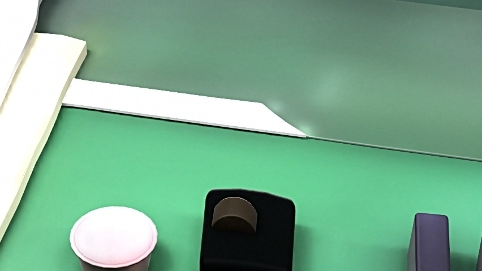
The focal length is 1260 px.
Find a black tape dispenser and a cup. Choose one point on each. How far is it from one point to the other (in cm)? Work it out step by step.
Black tape dispenser: pixel (252, 230), depth ≈ 124.7 cm
Cup: pixel (101, 237), depth ≈ 125.2 cm
Difference in the image plane ≈ 15.1 cm
Depth difference = 125.2 - 124.7 = 0.5 cm
Distance = √(difference in the image plane² + depth difference²) = √(15.1² + 0.5²) = 15.1 cm
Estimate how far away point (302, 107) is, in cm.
147.4
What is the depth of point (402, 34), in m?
1.589
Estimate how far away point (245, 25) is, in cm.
159.1
